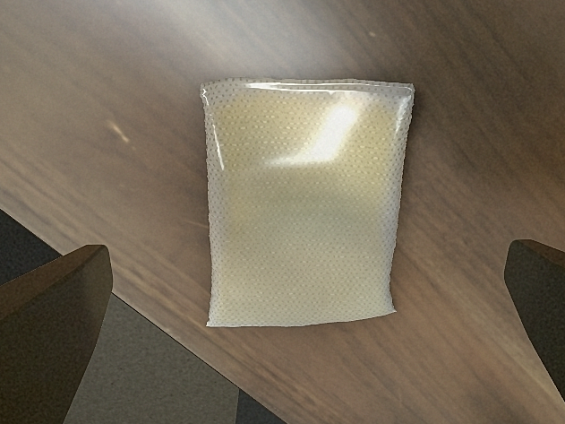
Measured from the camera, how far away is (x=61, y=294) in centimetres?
8.5

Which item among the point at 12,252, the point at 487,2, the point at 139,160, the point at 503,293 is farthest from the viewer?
the point at 12,252

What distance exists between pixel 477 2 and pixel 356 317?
0.134m

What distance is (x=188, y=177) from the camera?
7.92 inches

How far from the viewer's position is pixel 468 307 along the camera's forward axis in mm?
228

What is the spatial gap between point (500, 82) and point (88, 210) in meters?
0.172

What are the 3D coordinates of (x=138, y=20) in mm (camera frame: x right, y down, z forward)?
(-52, -69, 175)

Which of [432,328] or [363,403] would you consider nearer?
[432,328]

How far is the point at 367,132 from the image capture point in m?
0.178

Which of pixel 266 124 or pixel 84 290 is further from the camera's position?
pixel 266 124

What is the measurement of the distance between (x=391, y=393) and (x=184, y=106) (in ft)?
0.567

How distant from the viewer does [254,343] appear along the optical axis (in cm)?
23.7

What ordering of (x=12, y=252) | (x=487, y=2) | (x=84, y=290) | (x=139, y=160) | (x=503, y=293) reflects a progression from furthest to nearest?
(x=12, y=252), (x=503, y=293), (x=139, y=160), (x=487, y=2), (x=84, y=290)

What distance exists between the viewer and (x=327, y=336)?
0.235 meters

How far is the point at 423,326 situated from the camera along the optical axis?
0.233 m

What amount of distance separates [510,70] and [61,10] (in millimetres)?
166

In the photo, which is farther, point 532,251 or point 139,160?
point 139,160

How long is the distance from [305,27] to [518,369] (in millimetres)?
193

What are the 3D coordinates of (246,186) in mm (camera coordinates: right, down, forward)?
(-14, -10, 188)

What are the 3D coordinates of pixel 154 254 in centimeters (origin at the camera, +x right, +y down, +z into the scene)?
(-5.6, 1.8, 21.6)

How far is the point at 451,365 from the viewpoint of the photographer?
24.2cm

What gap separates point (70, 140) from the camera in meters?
0.195

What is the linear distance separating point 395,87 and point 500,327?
133 mm
